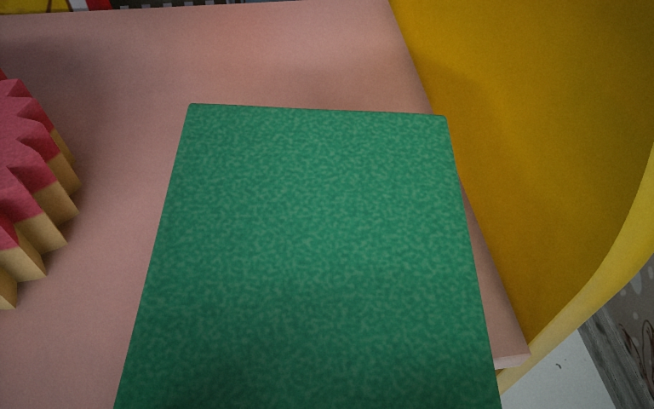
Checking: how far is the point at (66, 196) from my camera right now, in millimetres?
Roughly 168 millimetres from the viewpoint.
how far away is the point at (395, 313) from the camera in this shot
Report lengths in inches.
Around 3.8 inches.
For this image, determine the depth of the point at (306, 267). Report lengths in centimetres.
Its depth is about 10.1 centimetres.
